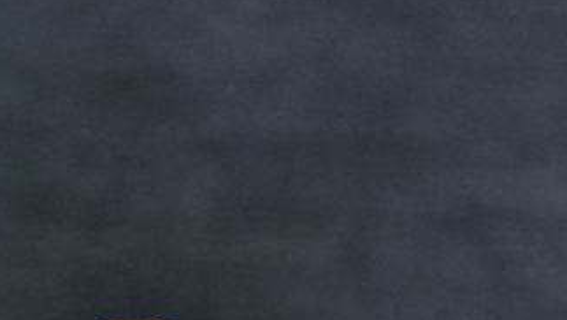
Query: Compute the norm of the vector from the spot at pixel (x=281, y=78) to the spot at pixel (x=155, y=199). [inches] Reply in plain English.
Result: roughly 2.7 in
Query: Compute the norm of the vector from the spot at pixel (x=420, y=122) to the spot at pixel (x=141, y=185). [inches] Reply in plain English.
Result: roughly 3.4 in
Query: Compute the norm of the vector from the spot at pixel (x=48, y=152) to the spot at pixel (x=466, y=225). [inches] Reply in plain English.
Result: roughly 4.6 in
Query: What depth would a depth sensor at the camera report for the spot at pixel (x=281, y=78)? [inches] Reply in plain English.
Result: Maybe 32.1 in.
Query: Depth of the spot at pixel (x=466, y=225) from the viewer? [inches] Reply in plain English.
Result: Its depth is about 30.1 in.
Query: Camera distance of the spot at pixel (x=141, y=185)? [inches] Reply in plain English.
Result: Close to 30.4 in.
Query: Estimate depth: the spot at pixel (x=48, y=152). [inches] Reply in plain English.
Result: Approximately 30.8 in.
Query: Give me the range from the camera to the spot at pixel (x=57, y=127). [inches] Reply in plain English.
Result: It's roughly 31.2 in from the lens.
